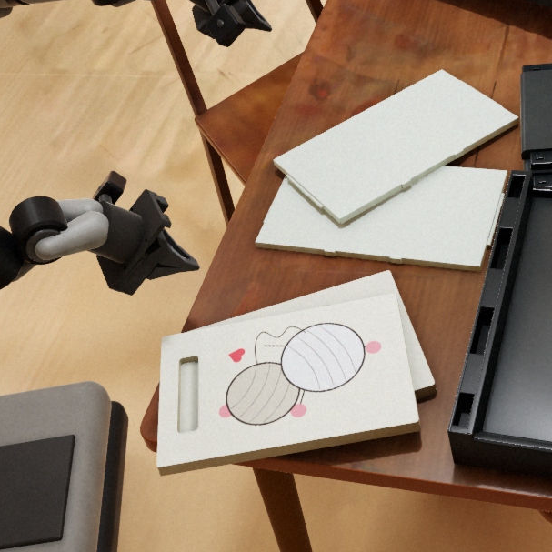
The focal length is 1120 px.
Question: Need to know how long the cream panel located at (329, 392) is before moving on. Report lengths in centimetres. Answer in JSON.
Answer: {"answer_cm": 27}

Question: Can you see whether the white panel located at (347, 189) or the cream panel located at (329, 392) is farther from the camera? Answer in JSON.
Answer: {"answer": "white panel"}

